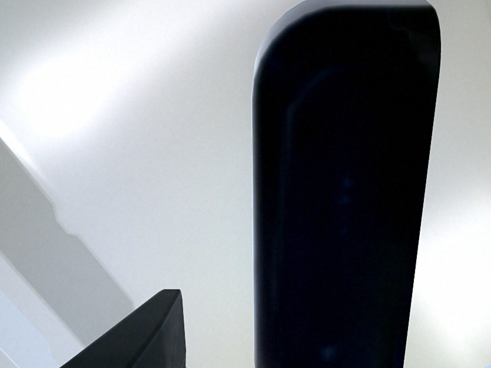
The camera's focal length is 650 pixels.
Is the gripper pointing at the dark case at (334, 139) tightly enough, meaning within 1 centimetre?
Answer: no
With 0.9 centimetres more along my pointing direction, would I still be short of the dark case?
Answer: yes
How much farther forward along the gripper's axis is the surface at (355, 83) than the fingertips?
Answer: 2.0 centimetres
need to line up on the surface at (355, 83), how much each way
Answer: 0.1 centimetres to the right, then 3.1 centimetres up
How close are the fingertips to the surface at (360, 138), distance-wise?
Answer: 3.0 centimetres
